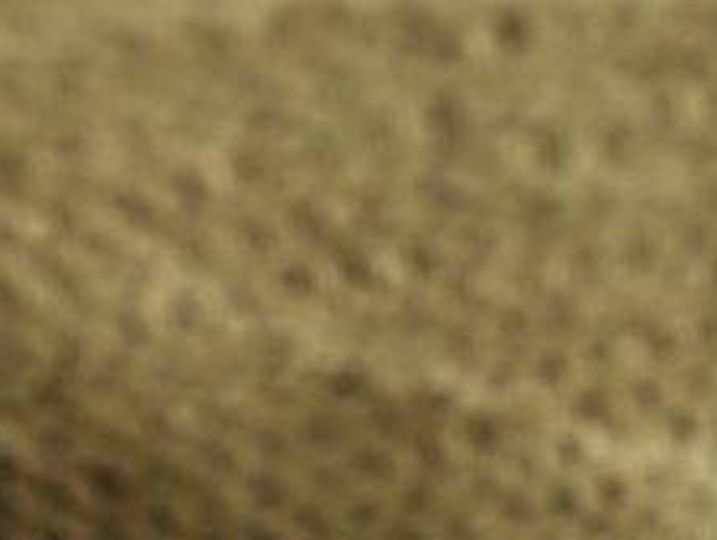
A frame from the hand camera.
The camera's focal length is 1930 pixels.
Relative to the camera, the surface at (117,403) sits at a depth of four inches.
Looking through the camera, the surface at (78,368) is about four inches away.
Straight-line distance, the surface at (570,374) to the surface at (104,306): one inch.
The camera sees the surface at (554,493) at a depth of four inches.
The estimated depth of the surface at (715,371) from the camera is four inches.
